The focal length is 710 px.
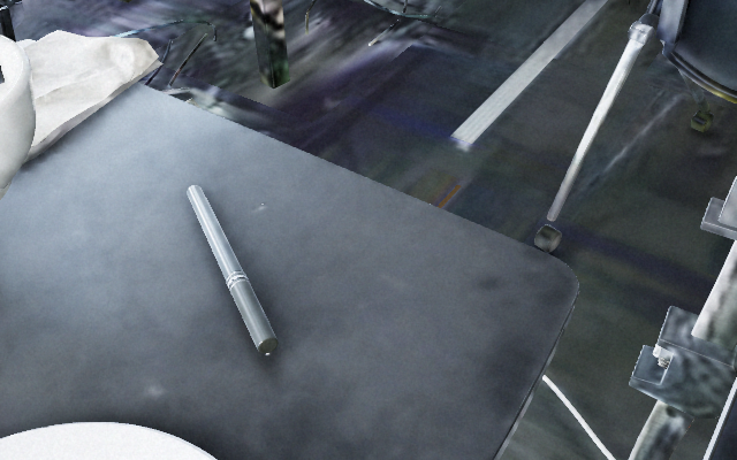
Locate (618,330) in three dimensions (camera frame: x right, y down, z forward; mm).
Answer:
(446, 179, 1257)

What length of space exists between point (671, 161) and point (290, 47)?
106.9cm

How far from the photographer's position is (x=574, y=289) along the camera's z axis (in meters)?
0.373

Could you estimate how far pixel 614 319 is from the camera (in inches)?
50.25

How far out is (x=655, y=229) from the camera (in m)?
1.447

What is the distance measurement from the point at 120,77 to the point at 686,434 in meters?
0.996

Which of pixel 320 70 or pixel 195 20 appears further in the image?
pixel 195 20

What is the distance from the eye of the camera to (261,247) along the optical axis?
0.399 meters

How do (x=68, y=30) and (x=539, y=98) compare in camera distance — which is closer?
(x=539, y=98)

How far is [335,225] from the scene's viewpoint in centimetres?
41.2

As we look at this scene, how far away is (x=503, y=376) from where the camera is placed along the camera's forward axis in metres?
0.333

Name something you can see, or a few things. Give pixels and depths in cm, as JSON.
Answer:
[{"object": "chair", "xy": [697, 56], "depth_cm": 114.2}]

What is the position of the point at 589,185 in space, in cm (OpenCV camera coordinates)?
(48.5, -9.8, 155.3)

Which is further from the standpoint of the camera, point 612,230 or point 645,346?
point 612,230

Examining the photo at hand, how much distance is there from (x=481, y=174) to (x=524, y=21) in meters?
0.764

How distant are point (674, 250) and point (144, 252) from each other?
4.084 feet

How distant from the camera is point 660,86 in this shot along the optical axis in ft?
6.049

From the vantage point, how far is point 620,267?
1370 millimetres
